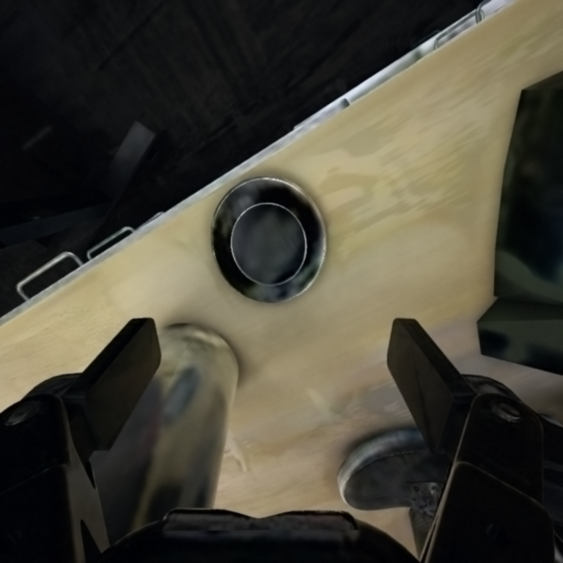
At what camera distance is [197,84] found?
88.5cm

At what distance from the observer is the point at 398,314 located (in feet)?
0.758

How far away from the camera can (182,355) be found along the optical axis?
19.6 cm

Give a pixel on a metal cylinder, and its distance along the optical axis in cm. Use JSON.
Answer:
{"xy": [268, 265], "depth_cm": 20.7}

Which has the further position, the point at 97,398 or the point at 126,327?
the point at 126,327

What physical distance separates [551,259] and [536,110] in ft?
0.297

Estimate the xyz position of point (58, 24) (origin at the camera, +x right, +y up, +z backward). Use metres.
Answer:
(-0.663, 0.763, -0.826)

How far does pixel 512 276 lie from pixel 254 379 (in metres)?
0.221

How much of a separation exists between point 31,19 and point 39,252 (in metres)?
0.751

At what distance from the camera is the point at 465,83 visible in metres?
0.168

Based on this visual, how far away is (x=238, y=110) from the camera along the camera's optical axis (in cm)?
91.3

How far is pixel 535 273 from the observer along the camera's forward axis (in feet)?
0.611

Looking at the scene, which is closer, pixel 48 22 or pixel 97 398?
pixel 97 398

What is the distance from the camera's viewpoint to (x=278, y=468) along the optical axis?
12.16 inches

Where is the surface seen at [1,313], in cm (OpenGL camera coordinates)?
(-122.6, -13.9, -121.6)

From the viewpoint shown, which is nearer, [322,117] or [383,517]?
[322,117]

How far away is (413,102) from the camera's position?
171mm

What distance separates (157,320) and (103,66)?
104.7 centimetres
